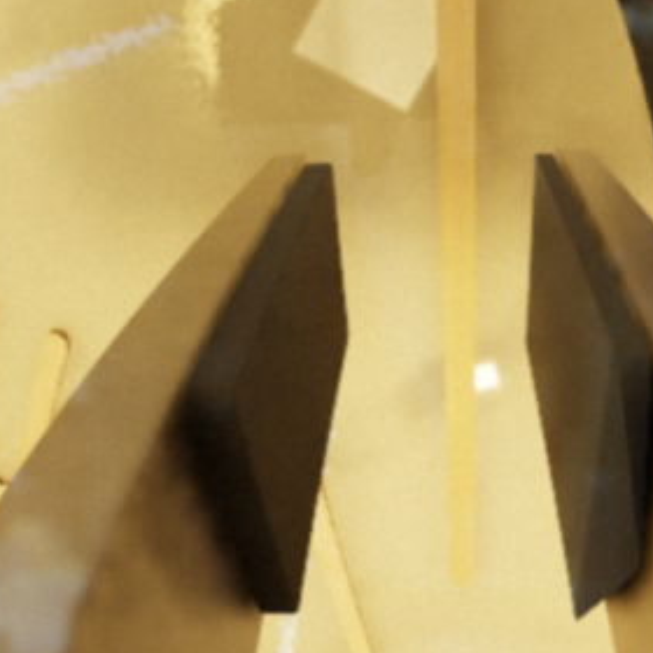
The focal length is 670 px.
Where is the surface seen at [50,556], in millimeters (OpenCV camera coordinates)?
(-13, 10, 27)

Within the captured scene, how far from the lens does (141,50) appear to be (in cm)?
9.8

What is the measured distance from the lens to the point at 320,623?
0.572 ft

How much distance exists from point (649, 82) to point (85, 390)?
0.366 meters

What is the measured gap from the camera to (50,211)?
0.116 metres

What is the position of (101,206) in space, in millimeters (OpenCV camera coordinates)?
(-41, -21, 114)

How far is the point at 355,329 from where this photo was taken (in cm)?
12.0

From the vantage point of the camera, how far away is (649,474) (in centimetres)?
3.6

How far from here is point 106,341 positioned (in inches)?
5.14

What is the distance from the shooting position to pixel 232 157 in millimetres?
106

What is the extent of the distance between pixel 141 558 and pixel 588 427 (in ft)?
0.098

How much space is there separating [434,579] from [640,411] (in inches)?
5.34

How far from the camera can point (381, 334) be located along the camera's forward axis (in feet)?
0.394

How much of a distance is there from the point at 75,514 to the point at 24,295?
111mm

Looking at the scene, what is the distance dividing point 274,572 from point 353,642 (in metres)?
0.147

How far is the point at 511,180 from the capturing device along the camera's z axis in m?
0.101

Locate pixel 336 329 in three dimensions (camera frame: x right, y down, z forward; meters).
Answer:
(0.001, 0.000, 0.074)

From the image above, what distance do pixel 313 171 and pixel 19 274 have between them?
8.3 centimetres
